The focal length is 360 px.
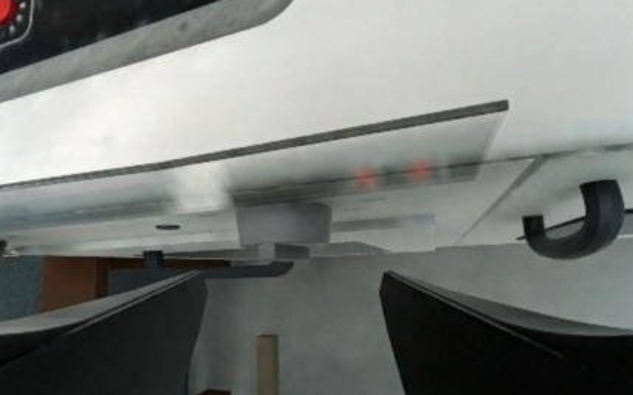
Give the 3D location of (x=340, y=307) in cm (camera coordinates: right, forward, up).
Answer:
(3.8, 60.8, -18.5)

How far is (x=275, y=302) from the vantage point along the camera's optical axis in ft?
2.111

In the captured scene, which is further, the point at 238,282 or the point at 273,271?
the point at 238,282

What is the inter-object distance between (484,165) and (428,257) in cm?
52.0

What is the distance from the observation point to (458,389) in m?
0.069

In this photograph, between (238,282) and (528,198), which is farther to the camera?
(238,282)

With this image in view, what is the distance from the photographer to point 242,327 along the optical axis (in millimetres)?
654

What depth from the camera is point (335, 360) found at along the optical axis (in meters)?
0.595

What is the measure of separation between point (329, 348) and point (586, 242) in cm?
54.1

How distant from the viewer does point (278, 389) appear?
1.999 feet

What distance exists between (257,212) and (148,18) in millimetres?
70

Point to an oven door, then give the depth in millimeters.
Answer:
[188,242], 209 millimeters

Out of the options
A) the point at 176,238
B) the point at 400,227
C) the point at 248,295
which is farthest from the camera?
the point at 248,295

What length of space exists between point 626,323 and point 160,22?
633mm

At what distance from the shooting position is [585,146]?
0.079 meters

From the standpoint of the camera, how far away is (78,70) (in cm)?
12.0

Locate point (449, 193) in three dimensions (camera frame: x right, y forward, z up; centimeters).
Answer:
(4.3, 12.3, 0.1)

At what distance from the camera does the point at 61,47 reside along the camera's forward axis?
0.123 m
